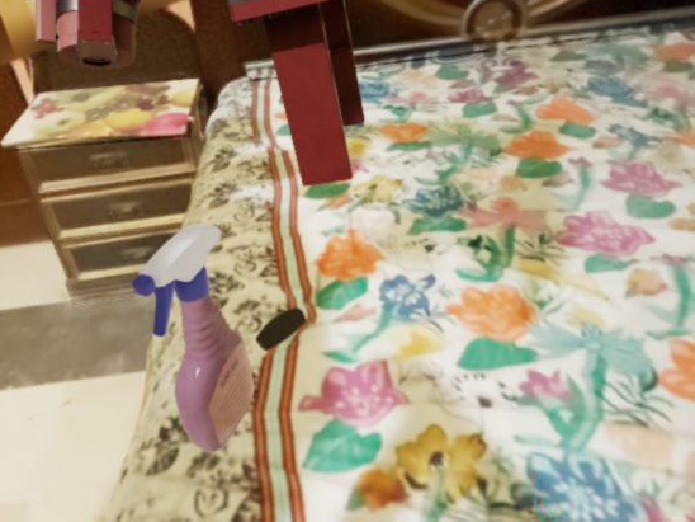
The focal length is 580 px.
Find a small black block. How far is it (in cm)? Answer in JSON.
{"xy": [279, 329], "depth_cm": 71.7}
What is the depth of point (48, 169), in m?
1.326
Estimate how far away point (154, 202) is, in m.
1.402
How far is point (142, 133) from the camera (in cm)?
127.0
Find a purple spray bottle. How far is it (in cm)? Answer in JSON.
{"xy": [217, 396], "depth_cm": 57.1}
